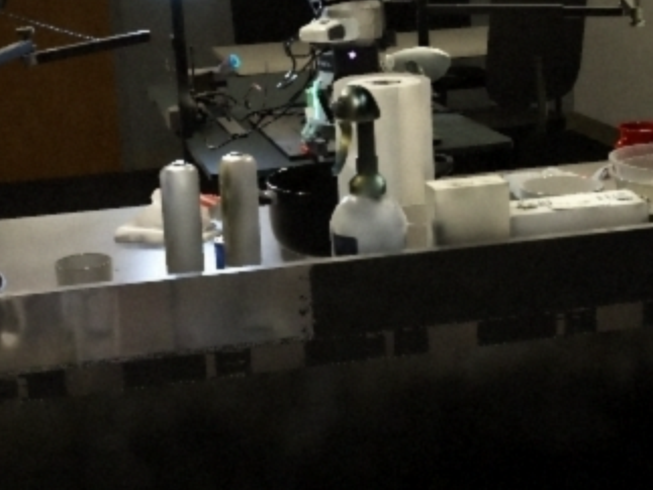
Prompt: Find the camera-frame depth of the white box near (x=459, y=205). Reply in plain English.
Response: Its depth is about 1.67 meters.

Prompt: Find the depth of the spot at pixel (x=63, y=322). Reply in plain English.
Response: Its depth is about 1.59 meters.

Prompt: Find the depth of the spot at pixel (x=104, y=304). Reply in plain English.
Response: Its depth is about 1.59 meters.

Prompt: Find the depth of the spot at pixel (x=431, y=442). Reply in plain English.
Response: Its depth is about 1.89 meters.

